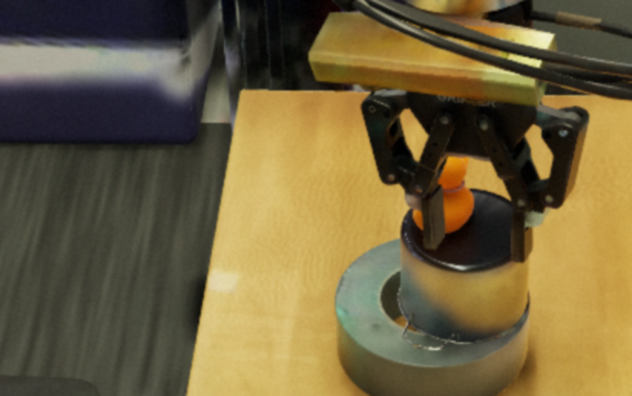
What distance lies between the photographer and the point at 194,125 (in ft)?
8.598

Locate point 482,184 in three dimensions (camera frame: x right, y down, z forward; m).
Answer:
(0.137, -0.011, 1.390)

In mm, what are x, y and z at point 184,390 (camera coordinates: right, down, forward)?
(-173, 254, 2243)

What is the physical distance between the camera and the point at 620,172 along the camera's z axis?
1396 mm

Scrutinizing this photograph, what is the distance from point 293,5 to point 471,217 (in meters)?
1.456

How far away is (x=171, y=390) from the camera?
224.4 centimetres

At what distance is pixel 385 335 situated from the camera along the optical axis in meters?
1.189

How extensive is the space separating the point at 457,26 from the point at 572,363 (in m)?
0.496

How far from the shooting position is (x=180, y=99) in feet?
8.461

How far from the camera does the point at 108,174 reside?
260.5 cm

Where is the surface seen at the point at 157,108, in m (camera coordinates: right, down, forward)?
(-0.239, -0.135, 2.591)

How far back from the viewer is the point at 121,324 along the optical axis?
2346 millimetres

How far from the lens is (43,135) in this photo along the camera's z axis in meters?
2.638

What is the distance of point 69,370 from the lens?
7.481 ft
